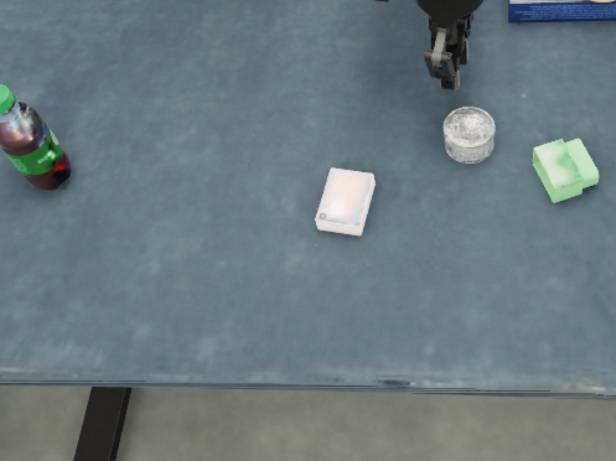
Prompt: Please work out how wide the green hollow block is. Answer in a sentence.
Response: The green hollow block is approximately 6 cm in width.

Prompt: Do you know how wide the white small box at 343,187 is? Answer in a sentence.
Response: Width-wise, the white small box at 343,187 comes in at 6 cm.

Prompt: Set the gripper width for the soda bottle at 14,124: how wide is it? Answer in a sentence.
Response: The real width of the soda bottle at 14,124 is roughly 6 cm.

